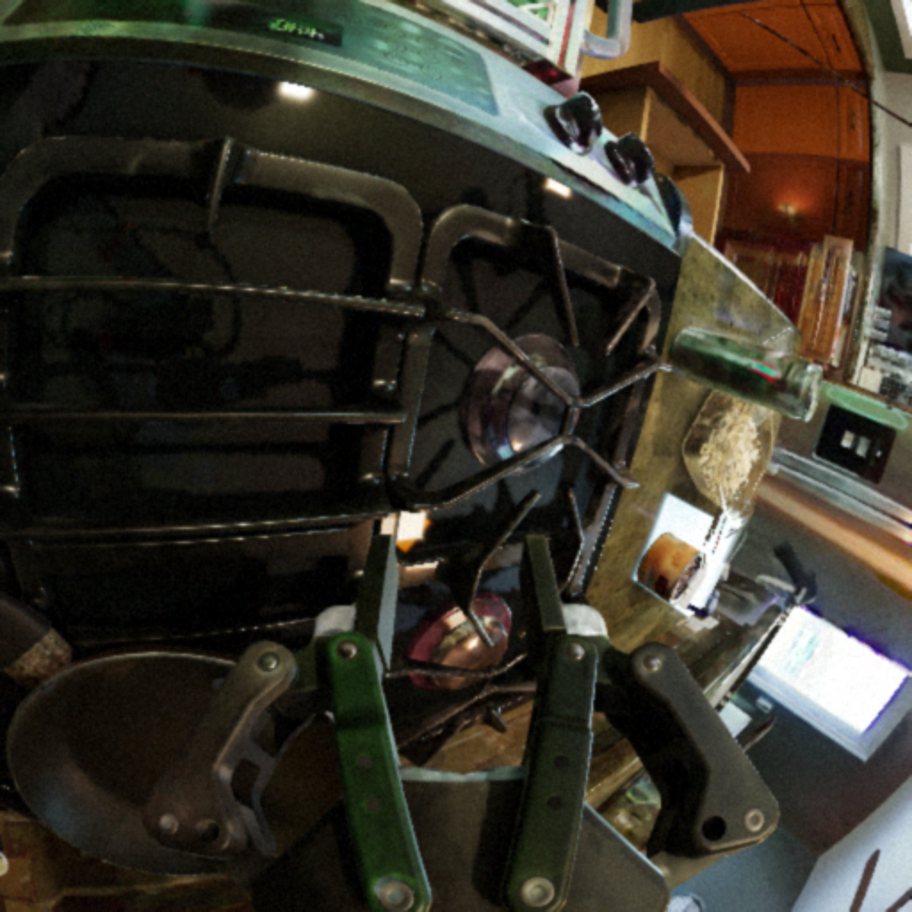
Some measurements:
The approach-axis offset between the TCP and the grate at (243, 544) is 2 in.
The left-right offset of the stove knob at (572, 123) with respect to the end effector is 3 in right.
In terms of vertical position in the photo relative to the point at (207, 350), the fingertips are further down.
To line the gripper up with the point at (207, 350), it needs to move 5 in left.
